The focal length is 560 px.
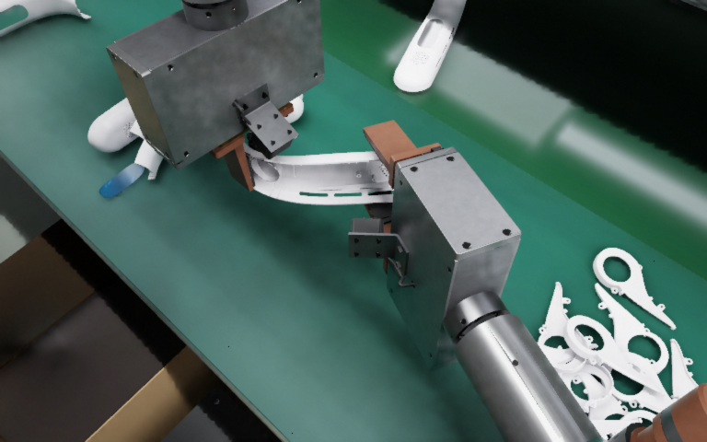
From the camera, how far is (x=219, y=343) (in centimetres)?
55.1

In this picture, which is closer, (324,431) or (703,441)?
(703,441)

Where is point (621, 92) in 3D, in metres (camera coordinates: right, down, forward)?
(0.348, -0.167, 0.721)

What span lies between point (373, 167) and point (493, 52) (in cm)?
40.0

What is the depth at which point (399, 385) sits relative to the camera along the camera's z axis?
0.521 m

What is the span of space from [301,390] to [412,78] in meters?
0.418

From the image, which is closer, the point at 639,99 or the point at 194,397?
the point at 639,99

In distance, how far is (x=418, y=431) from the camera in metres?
0.498

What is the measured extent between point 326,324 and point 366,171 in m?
0.173

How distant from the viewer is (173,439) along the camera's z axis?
85.5cm

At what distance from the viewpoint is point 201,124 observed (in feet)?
1.270

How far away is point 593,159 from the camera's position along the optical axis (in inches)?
26.29

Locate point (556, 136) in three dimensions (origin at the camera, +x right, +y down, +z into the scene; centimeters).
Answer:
(25.2, -10.4, 68.9)

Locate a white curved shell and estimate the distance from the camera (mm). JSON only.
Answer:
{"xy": [446, 12], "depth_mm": 783}

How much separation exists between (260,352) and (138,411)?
18.46 inches

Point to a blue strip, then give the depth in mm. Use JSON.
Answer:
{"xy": [111, 186], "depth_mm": 658}

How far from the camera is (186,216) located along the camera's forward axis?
632mm

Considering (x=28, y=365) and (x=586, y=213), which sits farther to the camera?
(x=28, y=365)

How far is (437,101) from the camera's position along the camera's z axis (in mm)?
729

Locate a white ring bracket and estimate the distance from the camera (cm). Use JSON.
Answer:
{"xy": [631, 289], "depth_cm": 55.1}
